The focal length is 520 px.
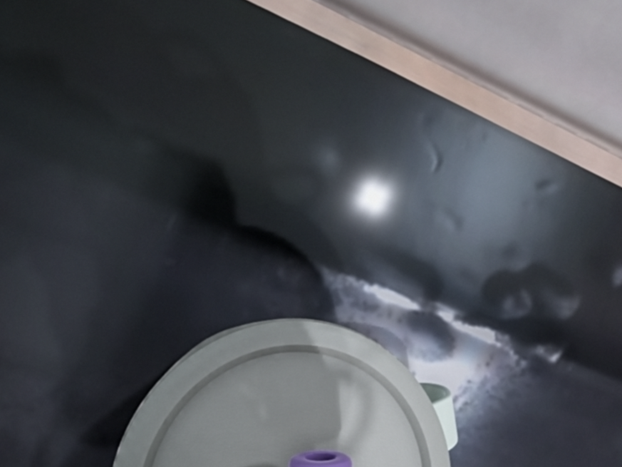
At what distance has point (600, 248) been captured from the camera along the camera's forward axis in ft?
0.88

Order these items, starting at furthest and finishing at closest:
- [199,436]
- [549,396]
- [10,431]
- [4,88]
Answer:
[549,396]
[4,88]
[10,431]
[199,436]

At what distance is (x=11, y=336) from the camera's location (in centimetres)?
20.8

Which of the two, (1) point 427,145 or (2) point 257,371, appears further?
(1) point 427,145

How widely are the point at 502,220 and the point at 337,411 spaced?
164 millimetres

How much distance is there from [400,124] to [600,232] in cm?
12.5

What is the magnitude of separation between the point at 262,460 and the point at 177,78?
0.17 meters

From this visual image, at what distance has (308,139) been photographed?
0.806 ft

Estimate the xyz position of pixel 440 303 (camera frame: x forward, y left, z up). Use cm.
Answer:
(24.4, -6.3, -3.4)

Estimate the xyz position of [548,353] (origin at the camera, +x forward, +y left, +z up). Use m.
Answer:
(0.251, -0.121, -0.061)

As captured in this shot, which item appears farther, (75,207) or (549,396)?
(549,396)

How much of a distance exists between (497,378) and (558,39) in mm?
156

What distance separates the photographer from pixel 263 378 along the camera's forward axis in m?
0.13

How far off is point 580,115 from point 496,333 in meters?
0.12

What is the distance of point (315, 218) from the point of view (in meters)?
0.24

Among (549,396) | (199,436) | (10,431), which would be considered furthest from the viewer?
(549,396)

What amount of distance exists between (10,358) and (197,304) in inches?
2.84

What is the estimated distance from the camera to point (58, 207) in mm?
219

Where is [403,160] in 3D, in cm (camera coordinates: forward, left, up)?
(25.3, -4.6, 3.6)

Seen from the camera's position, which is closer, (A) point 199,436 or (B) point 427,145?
(A) point 199,436

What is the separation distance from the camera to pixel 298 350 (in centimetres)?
13.3

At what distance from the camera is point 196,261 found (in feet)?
0.74

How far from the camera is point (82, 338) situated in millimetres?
212
